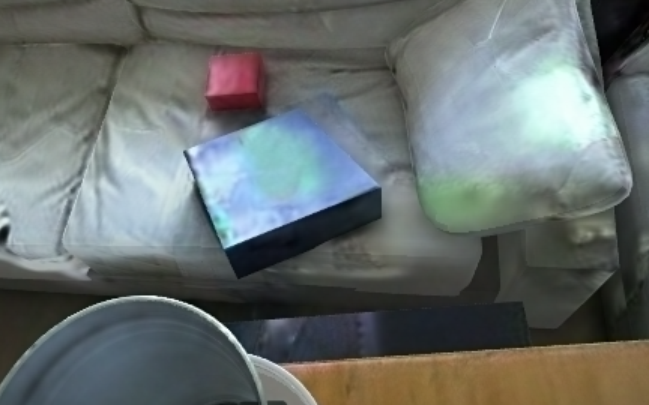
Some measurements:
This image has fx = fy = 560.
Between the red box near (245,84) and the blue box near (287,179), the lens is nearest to the blue box.
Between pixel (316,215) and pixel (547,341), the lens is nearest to pixel (316,215).
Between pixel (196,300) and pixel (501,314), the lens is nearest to pixel (501,314).
